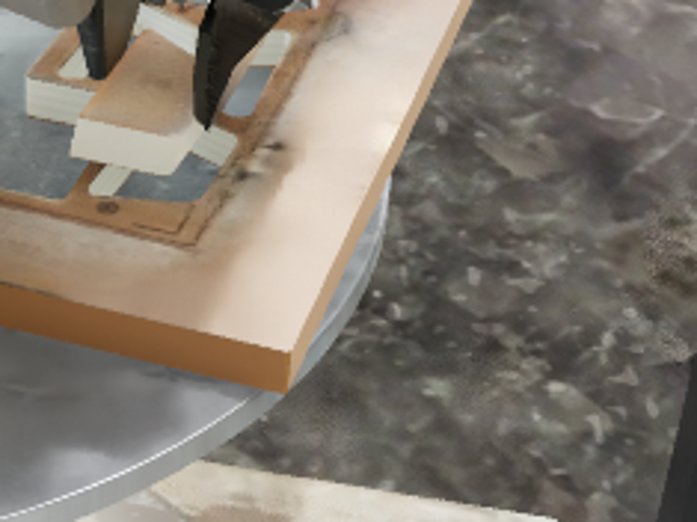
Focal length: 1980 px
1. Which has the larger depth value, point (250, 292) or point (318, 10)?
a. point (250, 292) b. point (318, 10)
b. point (318, 10)
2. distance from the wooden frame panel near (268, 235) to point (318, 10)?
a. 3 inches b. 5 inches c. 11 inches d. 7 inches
b. 5 inches
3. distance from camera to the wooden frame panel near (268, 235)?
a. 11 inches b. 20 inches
b. 20 inches
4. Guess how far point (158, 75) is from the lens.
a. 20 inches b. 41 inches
a. 20 inches
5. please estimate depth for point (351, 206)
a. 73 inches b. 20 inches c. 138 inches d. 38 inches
b. 20 inches
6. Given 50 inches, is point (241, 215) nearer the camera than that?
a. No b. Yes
b. Yes
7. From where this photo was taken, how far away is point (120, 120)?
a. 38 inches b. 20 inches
b. 20 inches
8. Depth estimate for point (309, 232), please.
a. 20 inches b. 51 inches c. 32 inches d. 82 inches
a. 20 inches
